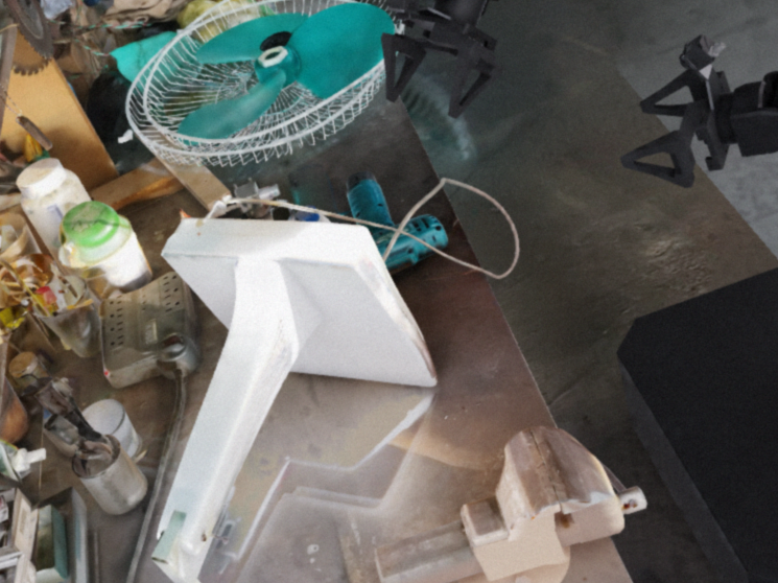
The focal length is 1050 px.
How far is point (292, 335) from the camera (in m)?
1.03
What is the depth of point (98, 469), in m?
1.19
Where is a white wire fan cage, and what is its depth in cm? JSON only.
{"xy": [340, 112], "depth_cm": 146.9}
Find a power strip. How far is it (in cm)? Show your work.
Position in the image: (162, 317)
Opposite edges: (100, 335), (195, 324)
Span in pixels = √((195 − 100)² + (335 − 324)²) = 96 px
Real span ≈ 12.7 cm
Distance from the camera = focal length × real span / span in pixels = 1050 × 12.7 / 96 = 138.9 cm
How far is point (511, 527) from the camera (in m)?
0.90
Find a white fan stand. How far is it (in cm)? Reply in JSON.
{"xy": [366, 323], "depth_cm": 105.4}
